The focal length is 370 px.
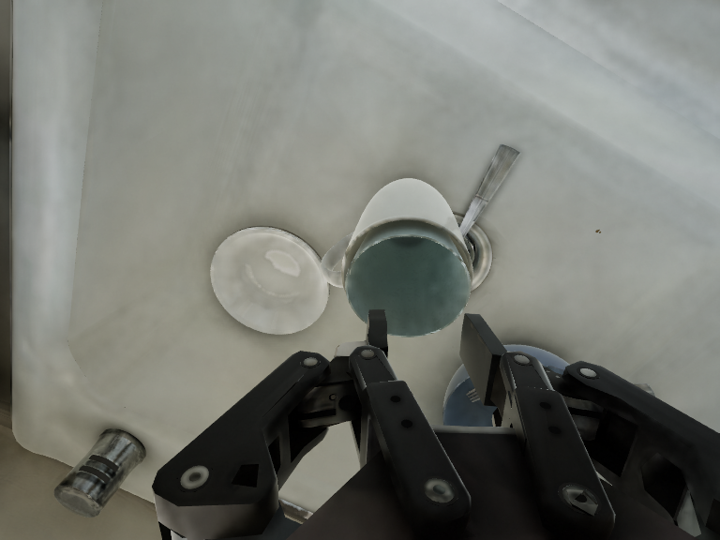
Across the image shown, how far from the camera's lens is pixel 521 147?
13.89 inches

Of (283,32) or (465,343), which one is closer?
(465,343)

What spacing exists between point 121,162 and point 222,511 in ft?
0.84

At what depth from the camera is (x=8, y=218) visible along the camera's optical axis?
25.8cm

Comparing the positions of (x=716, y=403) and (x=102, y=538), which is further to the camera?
(x=102, y=538)

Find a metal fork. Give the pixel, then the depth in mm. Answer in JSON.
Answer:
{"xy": [494, 180], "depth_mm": 370}

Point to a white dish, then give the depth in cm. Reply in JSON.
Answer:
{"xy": [263, 297], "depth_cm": 46.6}

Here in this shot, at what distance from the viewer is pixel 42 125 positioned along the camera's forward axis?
204 millimetres

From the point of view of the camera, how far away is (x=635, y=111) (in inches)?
7.63

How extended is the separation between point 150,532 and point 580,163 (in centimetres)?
56.8

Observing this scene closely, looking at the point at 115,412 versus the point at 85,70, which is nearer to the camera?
the point at 85,70

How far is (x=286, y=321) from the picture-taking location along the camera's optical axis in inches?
17.97

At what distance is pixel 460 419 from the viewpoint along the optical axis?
484 mm

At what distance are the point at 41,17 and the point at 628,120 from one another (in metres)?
0.31

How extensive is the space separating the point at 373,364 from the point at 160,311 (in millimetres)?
368

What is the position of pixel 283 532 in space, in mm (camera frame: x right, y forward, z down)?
(-15, 73, 51)

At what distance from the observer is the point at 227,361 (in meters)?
0.42

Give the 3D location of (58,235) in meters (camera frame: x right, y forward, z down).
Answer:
(-0.199, 0.245, -0.023)

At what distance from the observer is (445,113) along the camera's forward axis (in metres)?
0.35

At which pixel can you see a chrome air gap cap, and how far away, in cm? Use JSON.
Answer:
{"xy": [97, 488], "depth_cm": 30.2}
